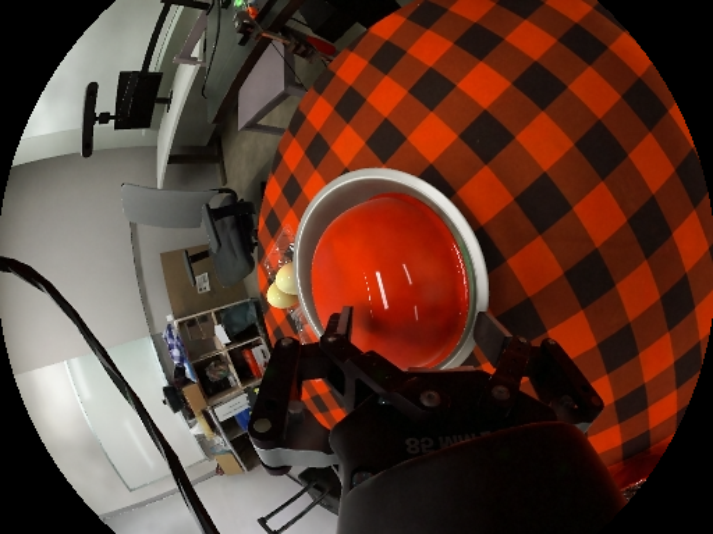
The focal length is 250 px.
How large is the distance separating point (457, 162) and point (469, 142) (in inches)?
0.92

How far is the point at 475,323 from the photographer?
0.15 m

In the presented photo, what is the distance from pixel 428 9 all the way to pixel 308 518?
200.2 cm

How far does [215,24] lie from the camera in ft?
1.09

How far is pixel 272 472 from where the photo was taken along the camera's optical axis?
0.197ft

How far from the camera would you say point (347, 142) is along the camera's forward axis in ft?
0.93

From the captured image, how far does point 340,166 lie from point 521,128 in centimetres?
21.5

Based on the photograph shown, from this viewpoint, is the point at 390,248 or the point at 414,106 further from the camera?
the point at 414,106

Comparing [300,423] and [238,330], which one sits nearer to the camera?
[300,423]

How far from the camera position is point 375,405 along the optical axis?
7.4 cm

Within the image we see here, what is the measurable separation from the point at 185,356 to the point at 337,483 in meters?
1.37

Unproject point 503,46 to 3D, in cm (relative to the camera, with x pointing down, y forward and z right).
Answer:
(-21.5, 14.1, 14.3)

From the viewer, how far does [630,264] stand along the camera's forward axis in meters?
0.12

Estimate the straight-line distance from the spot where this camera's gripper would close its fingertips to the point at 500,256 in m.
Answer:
0.11

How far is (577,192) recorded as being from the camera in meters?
0.14

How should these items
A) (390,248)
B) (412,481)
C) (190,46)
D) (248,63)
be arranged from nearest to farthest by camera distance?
(412,481) → (390,248) → (248,63) → (190,46)

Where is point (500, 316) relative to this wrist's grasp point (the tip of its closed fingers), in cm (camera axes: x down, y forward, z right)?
(1.4, 3.9, 9.9)

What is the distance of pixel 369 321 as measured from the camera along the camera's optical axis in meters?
0.15

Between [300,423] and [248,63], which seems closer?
[300,423]

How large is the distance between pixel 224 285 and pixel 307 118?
133.3 centimetres

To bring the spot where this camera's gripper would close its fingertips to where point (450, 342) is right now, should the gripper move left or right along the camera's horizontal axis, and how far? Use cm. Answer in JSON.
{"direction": "right", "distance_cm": 2.8}

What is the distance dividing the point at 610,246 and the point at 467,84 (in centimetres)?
20.0

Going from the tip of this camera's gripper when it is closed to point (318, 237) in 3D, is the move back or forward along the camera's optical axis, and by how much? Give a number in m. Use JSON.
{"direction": "forward", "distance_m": 0.089}

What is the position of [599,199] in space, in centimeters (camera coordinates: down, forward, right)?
(-5.6, 13.0, 20.2)

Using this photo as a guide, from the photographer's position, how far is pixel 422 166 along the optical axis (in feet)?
0.76

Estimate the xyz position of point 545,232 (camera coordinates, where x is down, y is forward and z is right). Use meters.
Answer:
(-0.029, 0.169, 0.163)

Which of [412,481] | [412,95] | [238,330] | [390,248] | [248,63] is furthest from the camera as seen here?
[238,330]
